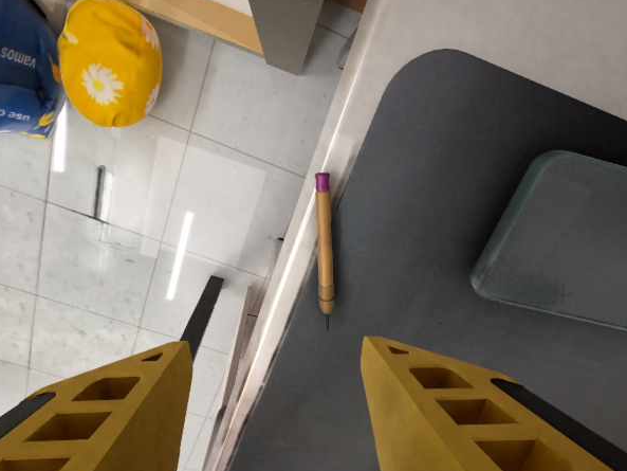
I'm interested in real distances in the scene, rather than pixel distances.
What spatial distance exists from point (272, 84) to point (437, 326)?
0.652 meters

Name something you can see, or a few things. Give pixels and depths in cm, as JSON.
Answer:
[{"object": "yellow floral cloth", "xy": [98, 56], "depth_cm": 48.4}, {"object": "green rectangular slab", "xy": [624, 220], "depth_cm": 15.6}]

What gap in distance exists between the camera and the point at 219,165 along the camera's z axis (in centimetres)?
71.5

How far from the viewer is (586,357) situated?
21.5 centimetres

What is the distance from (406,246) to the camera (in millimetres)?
170

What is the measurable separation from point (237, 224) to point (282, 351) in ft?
2.069

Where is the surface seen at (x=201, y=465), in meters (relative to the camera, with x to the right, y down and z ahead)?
(-0.474, 0.943, 1.134)

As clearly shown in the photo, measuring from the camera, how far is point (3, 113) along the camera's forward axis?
1.620 feet

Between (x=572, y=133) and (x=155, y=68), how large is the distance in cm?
65.7

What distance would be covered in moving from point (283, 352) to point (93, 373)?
13.9 centimetres

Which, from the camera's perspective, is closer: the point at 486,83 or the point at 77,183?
the point at 486,83

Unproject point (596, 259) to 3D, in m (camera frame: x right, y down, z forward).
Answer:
(0.140, 0.012, 0.163)

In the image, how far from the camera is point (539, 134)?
155 millimetres

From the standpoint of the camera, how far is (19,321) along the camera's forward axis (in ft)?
2.670

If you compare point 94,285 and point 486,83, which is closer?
point 486,83

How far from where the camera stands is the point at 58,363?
88.7cm

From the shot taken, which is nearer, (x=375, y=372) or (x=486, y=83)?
(x=375, y=372)

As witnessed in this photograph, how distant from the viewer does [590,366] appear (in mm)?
218
